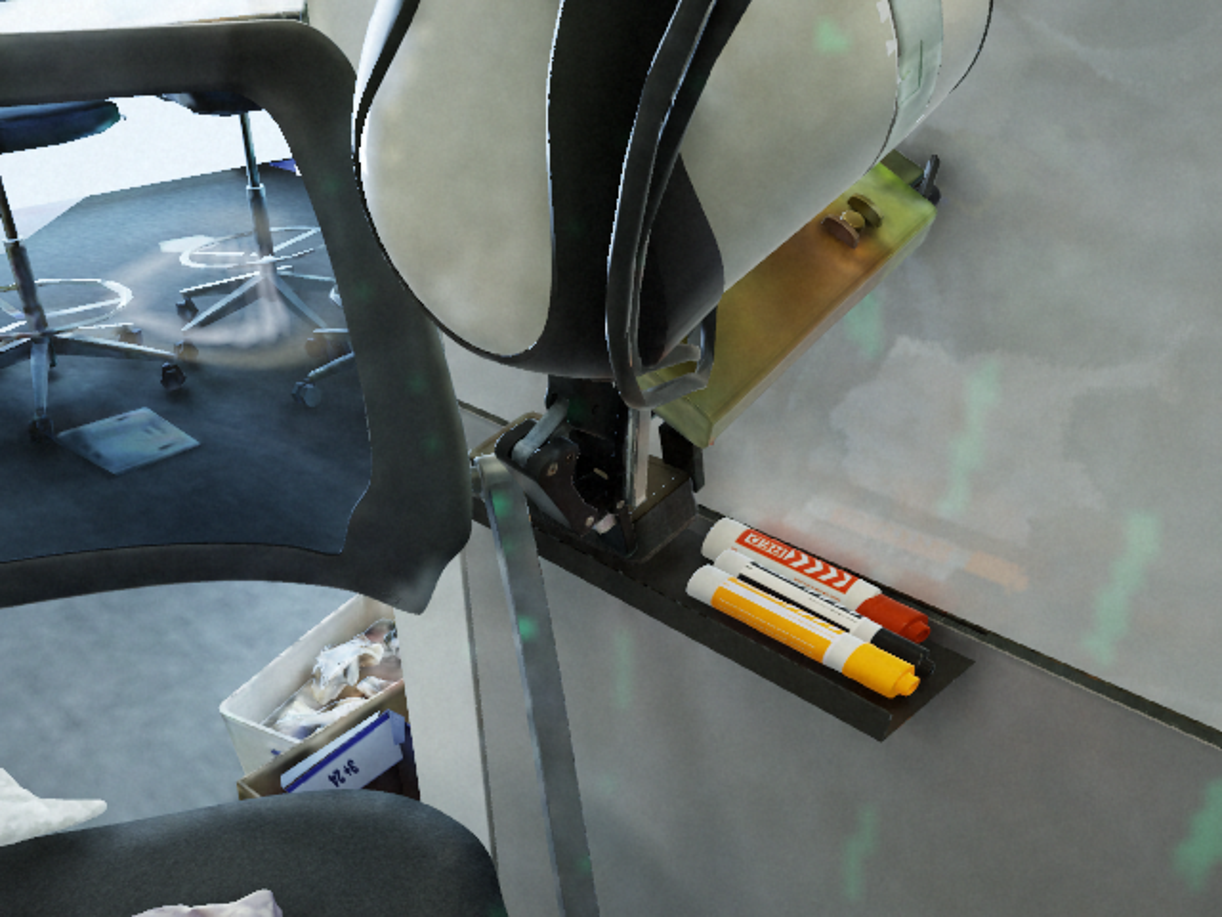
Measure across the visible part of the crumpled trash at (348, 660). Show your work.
Actual size ≈ 11.8 cm
Endpoints: (313, 682), (377, 643)
Size in the image = √((377 - 313)² + (682 - 643)²) = 75 px
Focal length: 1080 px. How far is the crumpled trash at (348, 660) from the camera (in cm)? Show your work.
Depth = focal length · actual size / size in the image = 1080 · 11.8 / 75 = 169.9 cm
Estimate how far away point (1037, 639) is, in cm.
47.0
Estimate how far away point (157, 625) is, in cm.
205.4
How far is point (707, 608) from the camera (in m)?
0.54
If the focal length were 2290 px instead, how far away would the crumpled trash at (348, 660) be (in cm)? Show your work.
Depth = focal length · actual size / size in the image = 2290 · 11.8 / 75 = 360.3 cm
